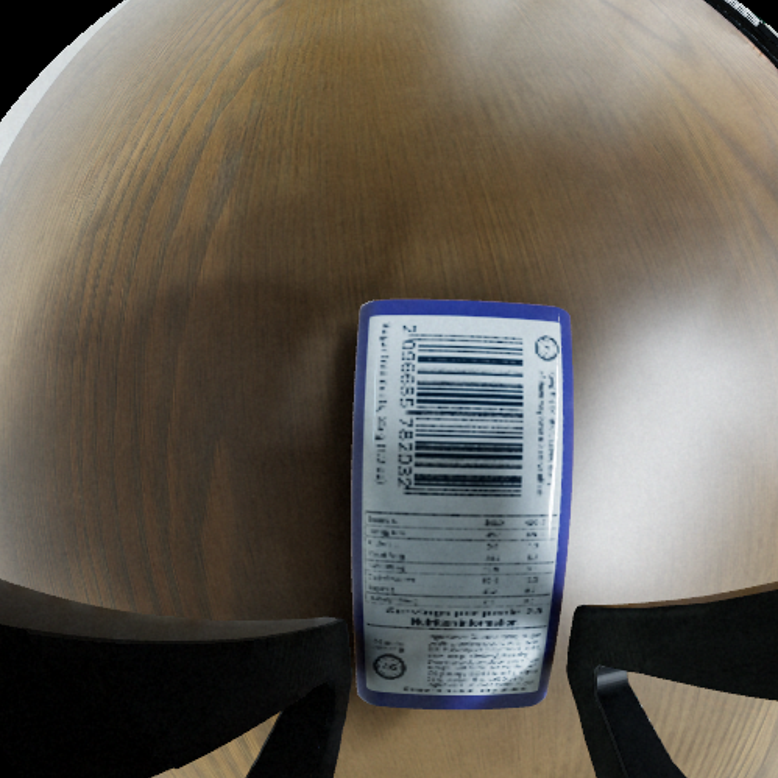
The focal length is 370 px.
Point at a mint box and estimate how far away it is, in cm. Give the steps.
Position in the image: (471, 368)
Opposite edges: (351, 504), (570, 504)
Span in the image = 570 − 351 = 219 px
Actual span ≈ 3.7 cm
Depth = focal length × actual span / span in the image = 370 × 3.7 / 219 = 6.3 cm
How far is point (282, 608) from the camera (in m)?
0.080
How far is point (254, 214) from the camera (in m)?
0.084
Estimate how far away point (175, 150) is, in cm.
8.6
